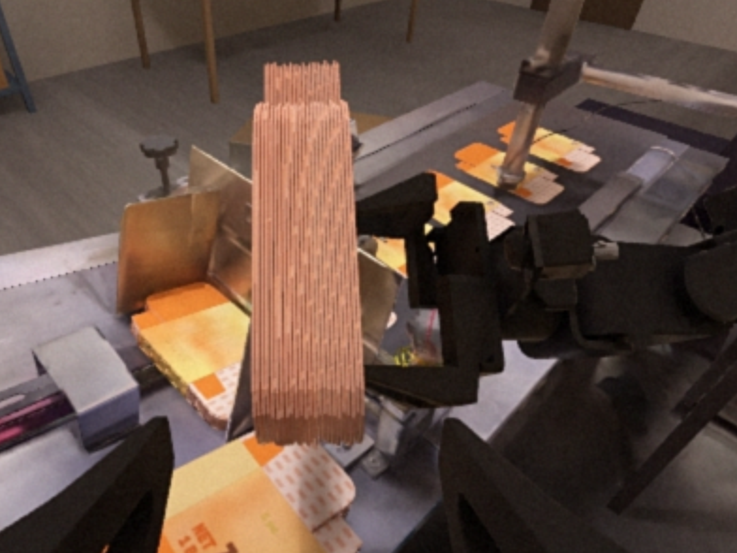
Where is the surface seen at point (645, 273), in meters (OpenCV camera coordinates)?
(0.166, -0.002, 0.327)

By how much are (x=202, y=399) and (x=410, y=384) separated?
0.835 ft

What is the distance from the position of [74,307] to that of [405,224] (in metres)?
0.409

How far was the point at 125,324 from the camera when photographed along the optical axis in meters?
0.522

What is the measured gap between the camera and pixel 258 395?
104 mm

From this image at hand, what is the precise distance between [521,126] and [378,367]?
24.60 inches

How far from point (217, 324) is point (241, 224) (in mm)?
116

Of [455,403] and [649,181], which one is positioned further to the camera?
[649,181]

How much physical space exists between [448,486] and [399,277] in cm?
32.3

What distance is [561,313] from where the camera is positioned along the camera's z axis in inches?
12.16

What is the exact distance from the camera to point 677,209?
894 mm

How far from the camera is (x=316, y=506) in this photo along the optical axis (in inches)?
14.10

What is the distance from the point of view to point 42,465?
14.36 inches

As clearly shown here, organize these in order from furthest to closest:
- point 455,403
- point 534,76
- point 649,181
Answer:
point 649,181
point 534,76
point 455,403

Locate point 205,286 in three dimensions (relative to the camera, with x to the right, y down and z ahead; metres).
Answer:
(-0.206, 0.013, 0.599)

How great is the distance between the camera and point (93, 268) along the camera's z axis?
23.21 inches

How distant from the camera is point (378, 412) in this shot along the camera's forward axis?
19.04 inches

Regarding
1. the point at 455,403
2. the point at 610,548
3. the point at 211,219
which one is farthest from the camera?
the point at 211,219

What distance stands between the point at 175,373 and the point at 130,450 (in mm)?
408

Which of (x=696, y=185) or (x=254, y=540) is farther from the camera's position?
(x=696, y=185)

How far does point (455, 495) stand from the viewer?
0.338 feet

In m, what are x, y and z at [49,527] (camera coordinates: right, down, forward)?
(-0.044, 0.034, 0.063)

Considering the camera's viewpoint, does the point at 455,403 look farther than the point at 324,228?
Yes
